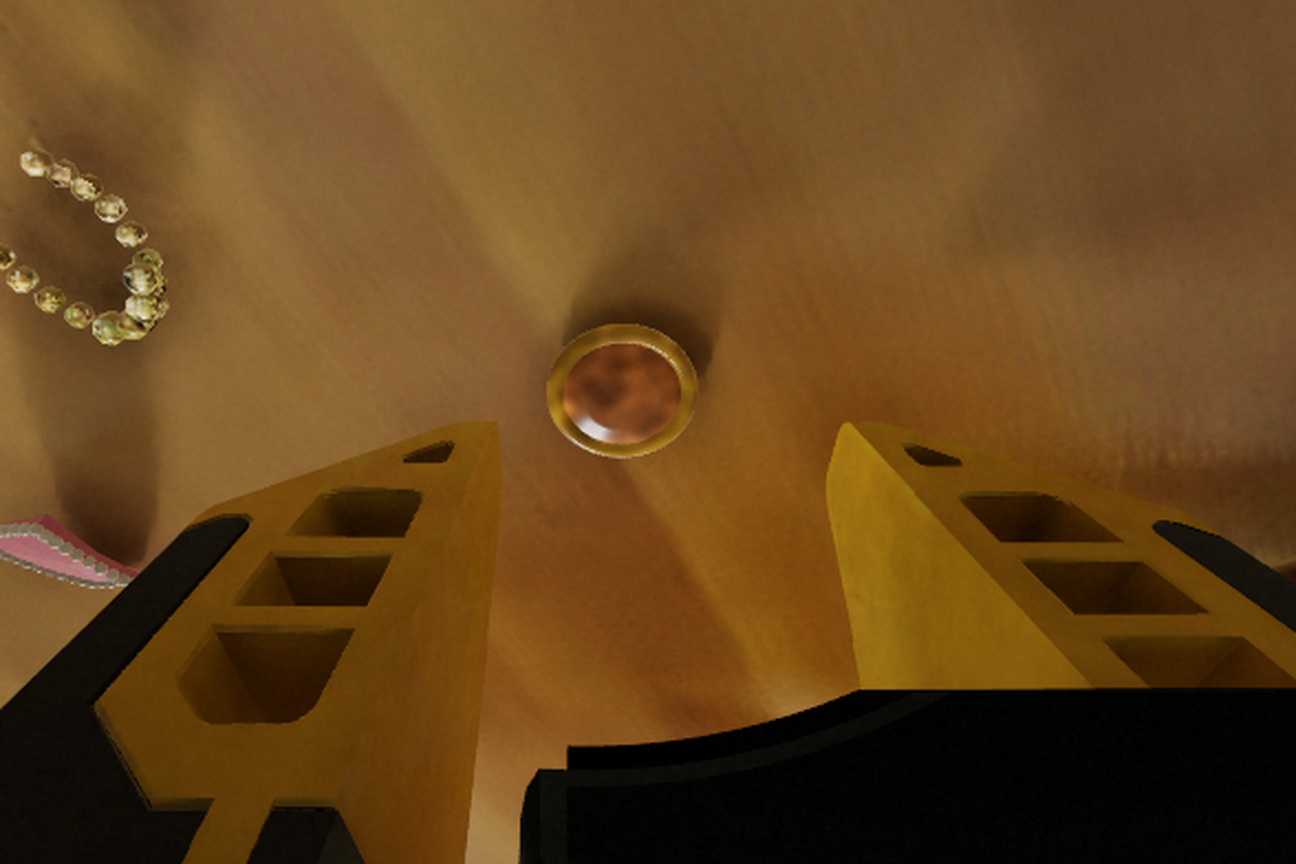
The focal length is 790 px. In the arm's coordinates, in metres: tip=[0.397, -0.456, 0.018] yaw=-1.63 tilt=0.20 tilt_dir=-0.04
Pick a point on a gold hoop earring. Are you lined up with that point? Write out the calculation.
Gold hoop earring: pixel (142, 274)
Where the gripper would land: (652, 370)
Gap right in the image ≈ -0.073 m
Gap up in the image ≈ 0.020 m
Image right, in the arm's axes = (cos(yaw), sin(yaw)) = (cos(-1.63), sin(-1.63)) = (-0.059, -0.998)
Image up, in the arm's axes = (-sin(yaw), cos(yaw)) = (0.998, -0.059)
Move = gap right × image right + gap up × image up = -0.073 × (-0.059, -0.998) + 0.020 × (0.998, -0.059) = (0.024, 0.072) m
New position = tip + move = (0.397, -0.456) + (0.024, 0.072) = (0.421, -0.384) m
Length of the move = √(0.024² + 0.072²) = 0.076 m
Lined up (within 0.02 m)? 0.076 ≥ 0.02, so no
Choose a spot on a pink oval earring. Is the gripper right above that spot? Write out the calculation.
Pink oval earring: pixel (29, 549)
Where the gripper would land: (652, 370)
Gap right in the image ≈ -0.105 m
Gap up in the image ≈ -0.030 m
Image right, in the arm's axes = (cos(yaw), sin(yaw)) = (cos(-1.63), sin(-1.63)) = (-0.059, -0.998)
Image up, in the arm's axes = (-sin(yaw), cos(yaw)) = (0.998, -0.059)
Move = gap right × image right + gap up × image up = -0.105 × (-0.059, -0.998) + (-0.030) × (0.998, -0.059) = (-0.024, 0.107) m
New position = tip + move = (0.397, -0.456) + (-0.024, 0.107) = (0.373, -0.349) m
Length of the move = √((-0.024)² + 0.107²) = 0.110 m
Lined up (within 0.02 m)? 0.110 ≥ 0.02, so no
